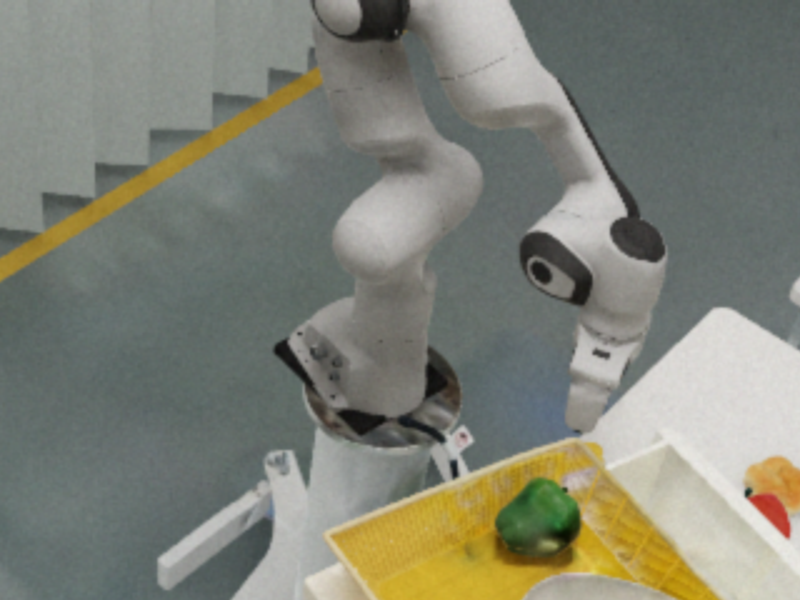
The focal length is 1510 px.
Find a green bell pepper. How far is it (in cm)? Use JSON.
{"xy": [518, 526], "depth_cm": 162.0}
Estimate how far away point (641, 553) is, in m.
1.649
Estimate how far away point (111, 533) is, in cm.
294.0
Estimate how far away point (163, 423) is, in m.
3.138
